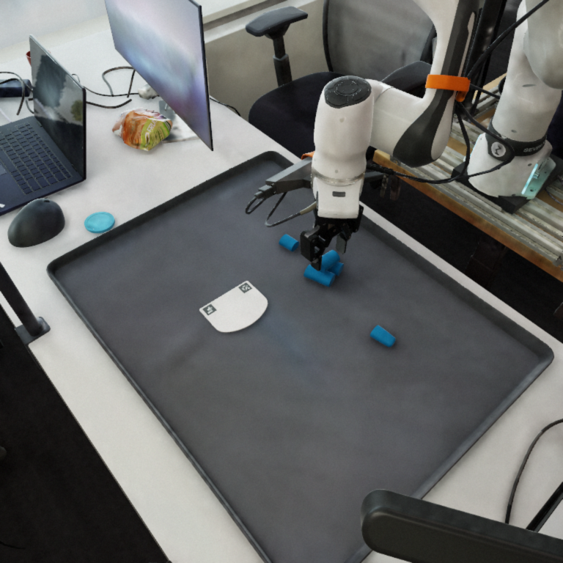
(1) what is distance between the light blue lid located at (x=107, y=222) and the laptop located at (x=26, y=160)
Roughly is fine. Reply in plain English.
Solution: The estimated distance from the laptop located at (x=26, y=160) to the light blue lid located at (x=107, y=222) is 0.3 m.
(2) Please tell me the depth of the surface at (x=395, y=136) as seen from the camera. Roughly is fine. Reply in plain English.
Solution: The estimated depth of the surface at (x=395, y=136) from the camera is 0.8 m.
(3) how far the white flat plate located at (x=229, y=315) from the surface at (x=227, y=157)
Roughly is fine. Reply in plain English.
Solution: The segment joining the white flat plate located at (x=229, y=315) and the surface at (x=227, y=157) has a length of 0.5 m.
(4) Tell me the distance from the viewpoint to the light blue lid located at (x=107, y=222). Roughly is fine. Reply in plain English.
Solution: The light blue lid located at (x=107, y=222) is at a depth of 1.2 m.
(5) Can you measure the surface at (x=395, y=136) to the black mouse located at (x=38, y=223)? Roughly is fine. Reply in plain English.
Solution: The black mouse located at (x=38, y=223) lies at a distance from the surface at (x=395, y=136) of about 0.8 m.
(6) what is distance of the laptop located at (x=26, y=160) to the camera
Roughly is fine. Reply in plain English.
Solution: The laptop located at (x=26, y=160) sits 1.3 m from the camera.
